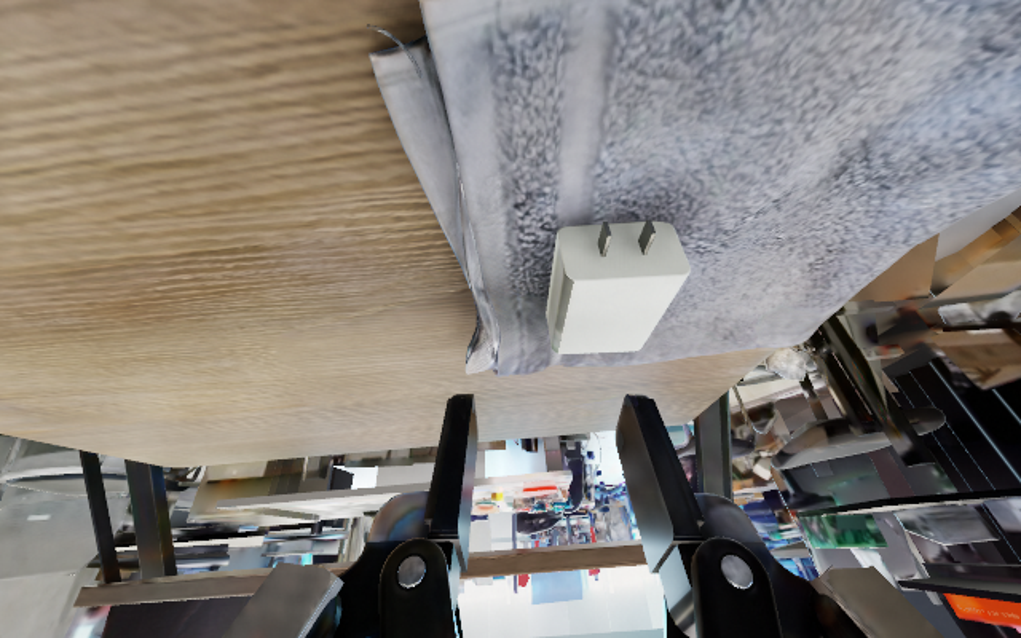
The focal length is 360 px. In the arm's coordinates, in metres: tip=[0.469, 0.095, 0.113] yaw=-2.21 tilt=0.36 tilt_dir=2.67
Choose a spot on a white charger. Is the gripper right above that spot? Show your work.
White charger: pixel (610, 273)
Going straight down, the gripper lands at: (530, 276)
Offset right in the image ~ 0.020 m
Offset up in the image ~ 0.025 m
Image right, in the arm's axes = (cos(yaw), sin(yaw)) = (cos(-2.21), sin(-2.21)) = (-0.597, -0.803)
Image up, in the arm's axes = (-sin(yaw), cos(yaw)) = (0.803, -0.597)
Move = offset right * image right + offset up * image up = 0.020 * (-0.597, -0.803) + 0.025 * (0.803, -0.597) = (0.008, -0.031) m
Target = tip + move = (0.469, 0.095) + (0.008, -0.031) = (0.477, 0.064) m
Distance to move = sqrt(0.008**2 + (-0.031)**2) = 0.032 m
Lined up (within 0.02 m)? 0.032 >= 0.02, so no
